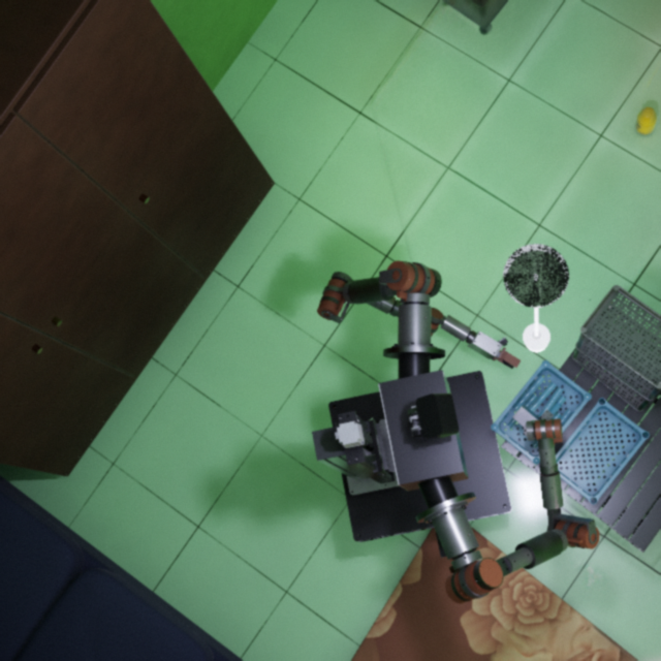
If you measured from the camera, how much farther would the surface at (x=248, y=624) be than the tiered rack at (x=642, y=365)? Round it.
Taking the tiered rack at (x=642, y=365) as the reference, the surface at (x=248, y=624) is farther away by 3 feet.
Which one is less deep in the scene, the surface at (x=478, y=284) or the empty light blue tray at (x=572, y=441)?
In the comparison between the surface at (x=478, y=284) and the empty light blue tray at (x=572, y=441), the closer to the camera is the empty light blue tray at (x=572, y=441).
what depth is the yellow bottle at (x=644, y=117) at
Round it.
From the viewpoint of this photo, the yellow bottle at (x=644, y=117) is 15 feet away.
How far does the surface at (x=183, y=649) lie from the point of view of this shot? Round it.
The image puts the surface at (x=183, y=649) at a depth of 14 feet.
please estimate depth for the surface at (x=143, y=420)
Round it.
The estimated depth of the surface at (x=143, y=420) from the camera is 16 feet.
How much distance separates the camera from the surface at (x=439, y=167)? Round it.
The camera is separated from the surface at (x=439, y=167) by 16 feet.
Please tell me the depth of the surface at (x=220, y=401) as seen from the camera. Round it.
Along the camera's viewing axis, the surface at (x=220, y=401) is 16 feet out.
